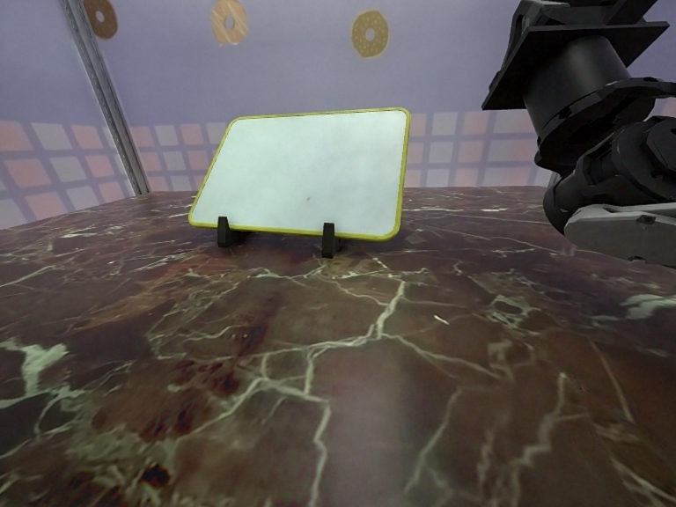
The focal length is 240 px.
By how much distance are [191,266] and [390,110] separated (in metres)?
0.339

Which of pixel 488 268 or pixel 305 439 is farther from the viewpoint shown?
pixel 488 268

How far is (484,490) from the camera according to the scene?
96 mm

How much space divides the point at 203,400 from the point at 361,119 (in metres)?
0.372

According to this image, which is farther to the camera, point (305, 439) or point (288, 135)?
point (288, 135)

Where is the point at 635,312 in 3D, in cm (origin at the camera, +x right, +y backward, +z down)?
(23.0, -18.6, 4.5)

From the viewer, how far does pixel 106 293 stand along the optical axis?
233mm

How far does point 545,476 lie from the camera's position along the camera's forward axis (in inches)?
3.90

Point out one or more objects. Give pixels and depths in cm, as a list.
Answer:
- black whiteboard stand (223, 237): 32.0 cm

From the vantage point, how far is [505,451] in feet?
0.353

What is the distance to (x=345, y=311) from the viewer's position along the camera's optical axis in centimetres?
19.8

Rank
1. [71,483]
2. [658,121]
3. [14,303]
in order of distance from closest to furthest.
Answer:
[71,483] → [658,121] → [14,303]

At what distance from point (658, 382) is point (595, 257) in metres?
0.185

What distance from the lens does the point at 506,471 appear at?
3.98 inches

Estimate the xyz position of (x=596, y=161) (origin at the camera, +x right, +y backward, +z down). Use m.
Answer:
(0.170, -0.158, -0.060)

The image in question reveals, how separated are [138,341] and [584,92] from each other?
366 mm

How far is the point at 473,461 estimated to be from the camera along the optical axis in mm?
104

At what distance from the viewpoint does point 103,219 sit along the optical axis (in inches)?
18.56
